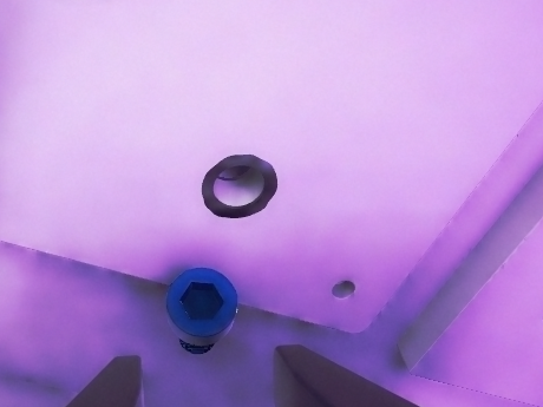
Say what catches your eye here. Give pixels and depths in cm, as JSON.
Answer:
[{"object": "small blue fastener", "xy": [197, 316], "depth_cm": 12.2}]

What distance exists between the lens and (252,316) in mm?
148

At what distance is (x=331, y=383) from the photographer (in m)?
0.091

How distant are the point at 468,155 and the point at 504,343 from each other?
50mm

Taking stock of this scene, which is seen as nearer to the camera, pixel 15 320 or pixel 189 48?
pixel 189 48

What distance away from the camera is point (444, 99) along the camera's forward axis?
11.6 centimetres

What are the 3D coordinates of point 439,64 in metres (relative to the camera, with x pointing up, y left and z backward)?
(0.021, -0.025, -0.112)

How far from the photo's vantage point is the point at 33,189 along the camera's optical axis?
111mm

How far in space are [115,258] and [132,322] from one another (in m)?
0.026

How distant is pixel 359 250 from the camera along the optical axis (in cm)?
13.1

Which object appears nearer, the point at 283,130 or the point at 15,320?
the point at 283,130

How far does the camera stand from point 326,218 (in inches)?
4.94

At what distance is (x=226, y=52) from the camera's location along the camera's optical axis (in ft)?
0.341

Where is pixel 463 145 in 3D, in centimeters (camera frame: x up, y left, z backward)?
(0.9, -3.1, -12.2)

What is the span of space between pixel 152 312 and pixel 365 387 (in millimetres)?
64

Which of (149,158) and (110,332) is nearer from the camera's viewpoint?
(149,158)

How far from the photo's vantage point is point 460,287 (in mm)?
148

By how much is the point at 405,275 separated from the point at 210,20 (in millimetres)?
63
